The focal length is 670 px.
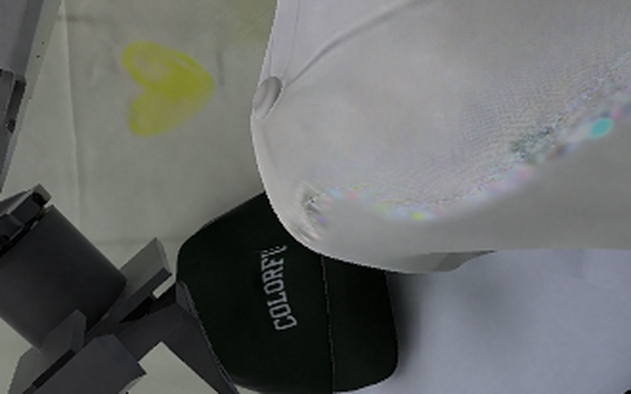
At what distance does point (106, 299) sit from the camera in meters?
0.324

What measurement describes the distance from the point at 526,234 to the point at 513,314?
173mm

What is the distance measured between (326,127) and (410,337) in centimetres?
28.8

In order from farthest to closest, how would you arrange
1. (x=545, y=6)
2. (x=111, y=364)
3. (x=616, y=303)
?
1. (x=616, y=303)
2. (x=111, y=364)
3. (x=545, y=6)

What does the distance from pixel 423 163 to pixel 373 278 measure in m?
0.284

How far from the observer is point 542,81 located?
0.586 feet

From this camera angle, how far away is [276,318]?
1.716ft

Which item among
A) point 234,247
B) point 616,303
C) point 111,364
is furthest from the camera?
point 234,247

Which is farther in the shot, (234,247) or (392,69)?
(234,247)

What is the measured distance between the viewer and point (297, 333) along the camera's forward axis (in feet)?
1.696

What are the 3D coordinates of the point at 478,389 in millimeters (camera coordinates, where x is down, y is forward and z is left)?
(114, 390, -96)

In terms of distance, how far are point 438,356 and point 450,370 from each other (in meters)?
0.013

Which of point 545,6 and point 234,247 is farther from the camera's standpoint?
point 234,247

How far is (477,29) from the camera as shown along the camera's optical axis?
0.590ft

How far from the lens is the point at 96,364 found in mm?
251

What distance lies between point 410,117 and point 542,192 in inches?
1.67

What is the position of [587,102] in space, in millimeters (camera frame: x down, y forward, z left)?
(-25, 179, -72)

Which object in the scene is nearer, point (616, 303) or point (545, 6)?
point (545, 6)

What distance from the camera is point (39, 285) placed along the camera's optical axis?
30.7 cm

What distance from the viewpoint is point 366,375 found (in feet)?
1.628

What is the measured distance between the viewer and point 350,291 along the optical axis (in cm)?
48.7

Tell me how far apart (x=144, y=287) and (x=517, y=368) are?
0.203m

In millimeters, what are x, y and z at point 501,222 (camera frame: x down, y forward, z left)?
(8, 194, -54)
